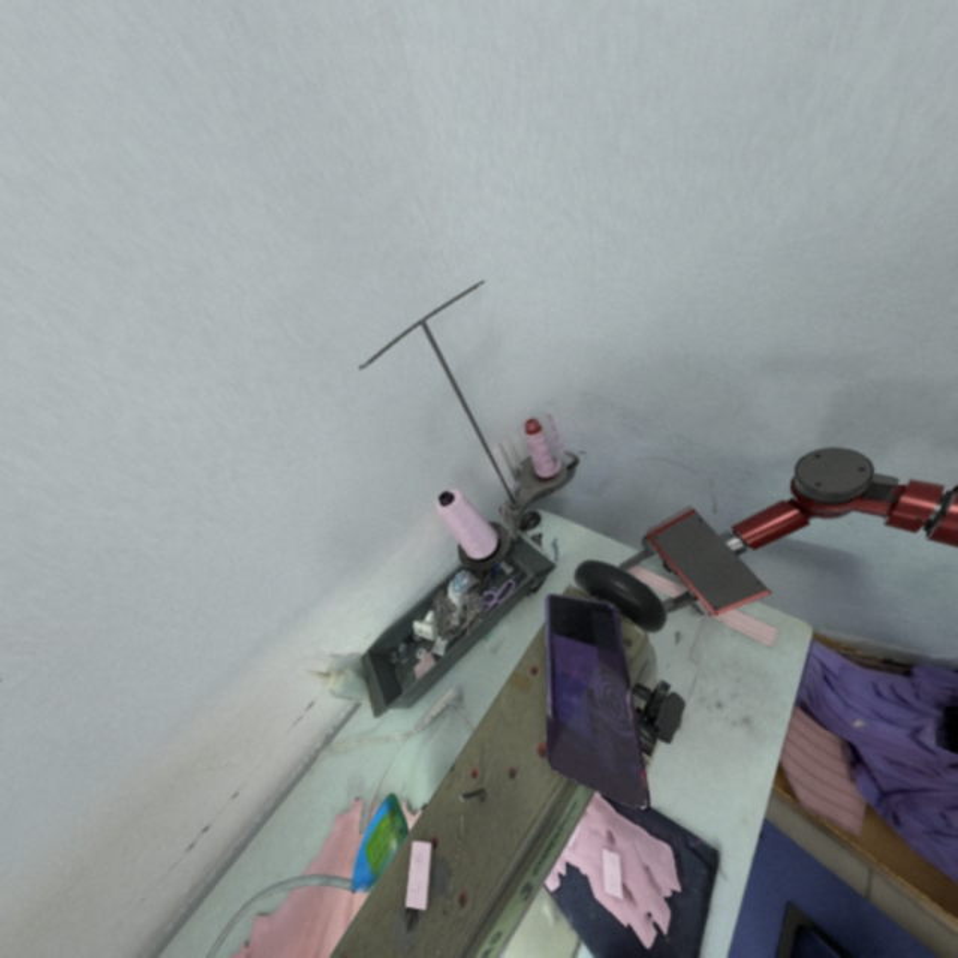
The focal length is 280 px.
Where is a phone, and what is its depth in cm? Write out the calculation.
Pixel: (581, 725)
Edges: (546, 712), (633, 697)
Apparent span = sqrt((633 - 546)^2 + (712 - 697)^2) = 88 px
True span: about 8.2 cm
Distance = focal length * true span / apparent span = 280 * 8.2 / 88 = 26.1 cm
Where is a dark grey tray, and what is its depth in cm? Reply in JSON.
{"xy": [379, 677], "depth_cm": 58.5}
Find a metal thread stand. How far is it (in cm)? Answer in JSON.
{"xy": [538, 487], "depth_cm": 70.3}
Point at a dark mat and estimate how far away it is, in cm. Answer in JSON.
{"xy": [606, 933], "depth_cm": 33.4}
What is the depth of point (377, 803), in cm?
49.2
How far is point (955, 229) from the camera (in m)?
0.260
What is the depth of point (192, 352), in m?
0.328
